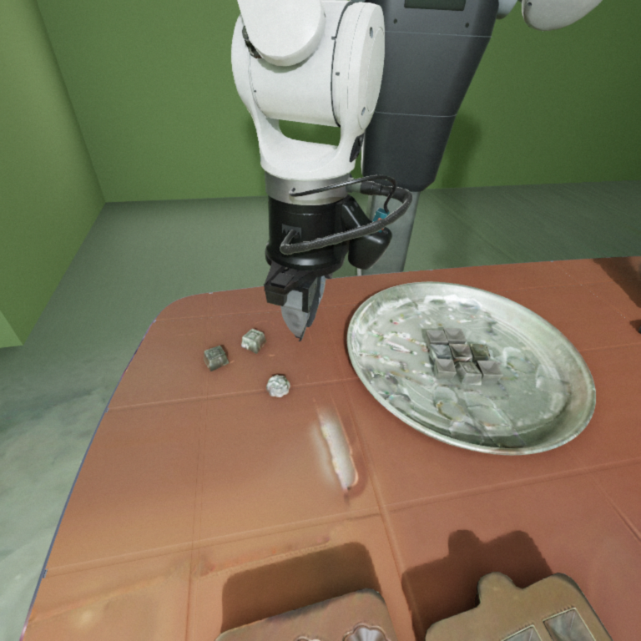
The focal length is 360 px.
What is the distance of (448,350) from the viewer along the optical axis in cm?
45.5

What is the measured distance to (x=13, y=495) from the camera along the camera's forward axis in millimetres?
1057

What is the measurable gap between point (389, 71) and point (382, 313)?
401 mm

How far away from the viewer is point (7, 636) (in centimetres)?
82.1

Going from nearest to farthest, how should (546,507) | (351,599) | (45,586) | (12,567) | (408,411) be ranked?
(351,599)
(45,586)
(546,507)
(408,411)
(12,567)

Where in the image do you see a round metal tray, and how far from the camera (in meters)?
(548, 381), 0.444 meters

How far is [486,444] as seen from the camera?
0.372 meters

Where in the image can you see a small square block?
(219, 360)

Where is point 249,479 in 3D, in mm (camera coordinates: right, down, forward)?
(-66, 147, 336)

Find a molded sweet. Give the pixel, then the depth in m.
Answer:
[489,370], 0.436 m

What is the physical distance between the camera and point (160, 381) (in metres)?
0.421

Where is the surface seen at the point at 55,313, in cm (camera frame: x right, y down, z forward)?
(-122.9, -3.3, 169.1)

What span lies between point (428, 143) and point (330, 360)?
46.8 centimetres

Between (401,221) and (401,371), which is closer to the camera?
(401,371)

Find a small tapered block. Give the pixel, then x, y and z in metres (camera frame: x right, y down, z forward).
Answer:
(255,337), at (-0.082, 0.022, 0.462)

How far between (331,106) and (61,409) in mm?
1463

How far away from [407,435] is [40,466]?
1.258 meters

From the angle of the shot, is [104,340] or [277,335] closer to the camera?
[277,335]

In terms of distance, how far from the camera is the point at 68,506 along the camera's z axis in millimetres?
312

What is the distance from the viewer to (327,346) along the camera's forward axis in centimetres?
47.6

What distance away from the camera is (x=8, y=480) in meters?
1.090
